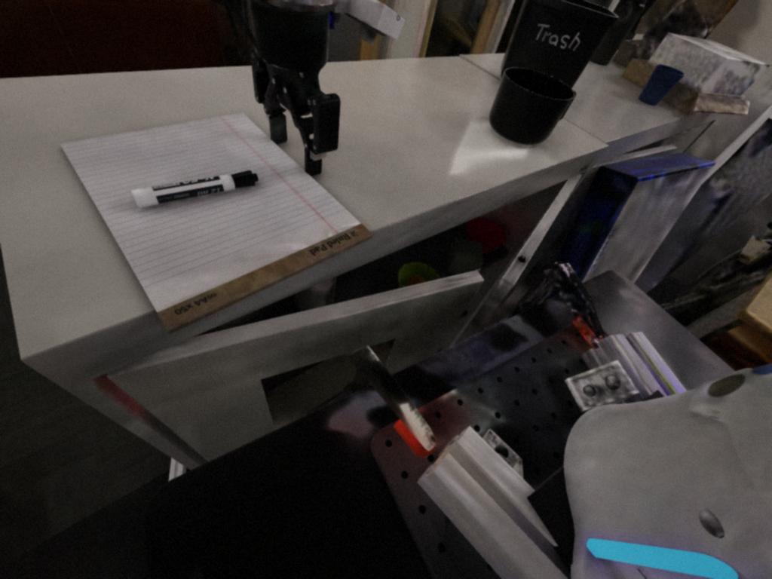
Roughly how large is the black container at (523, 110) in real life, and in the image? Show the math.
Actual size ≈ 12.0 cm
Edges: (495, 95), (560, 119)
Size in pixels = √((560 - 495)² + (119 - 95)²) = 69 px
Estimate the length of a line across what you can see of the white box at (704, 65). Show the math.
Actual size ≈ 28.9 cm
Edges: (659, 46), (750, 85)
Size in pixels = √((750 - 659)² + (85 - 46)²) = 99 px
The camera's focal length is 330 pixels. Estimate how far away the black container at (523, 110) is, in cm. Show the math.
Distance from the camera = focal length · actual size / size in pixels = 330 · 12.0 / 69 = 57.4 cm
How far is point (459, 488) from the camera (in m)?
0.213
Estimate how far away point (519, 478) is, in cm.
22.3
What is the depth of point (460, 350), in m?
0.348
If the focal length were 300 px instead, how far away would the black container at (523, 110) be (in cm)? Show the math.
Distance from the camera = focal length · actual size / size in pixels = 300 · 12.0 / 69 = 52.2 cm
